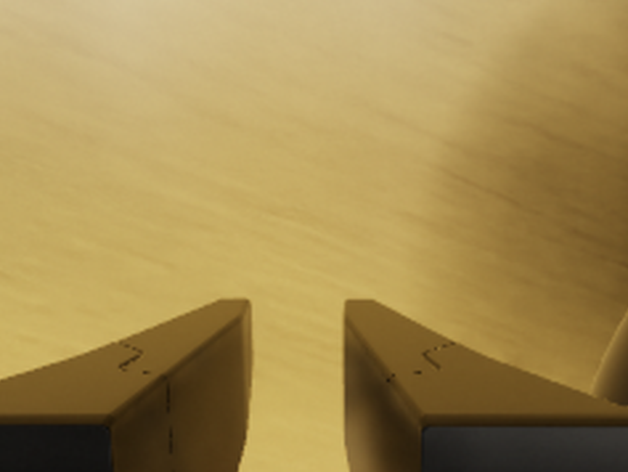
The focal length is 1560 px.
Of the spot at column 578, row 364 and the spot at column 377, row 454, the camera is closer to the spot at column 377, row 454.
The picture puts the spot at column 316, row 200 at a depth of 0.32 m.
Measured from the camera, the spot at column 327, row 247 is 0.33 m away.
Seen from the camera, the spot at column 43, row 287 lies at a depth of 0.34 m.
The spot at column 563, row 147 appears at a camera distance of 0.30 m.
From the spot at column 316, row 200 to the spot at column 43, row 287 it is 0.07 m.
The picture puts the spot at column 470, row 274 at a depth of 0.33 m.
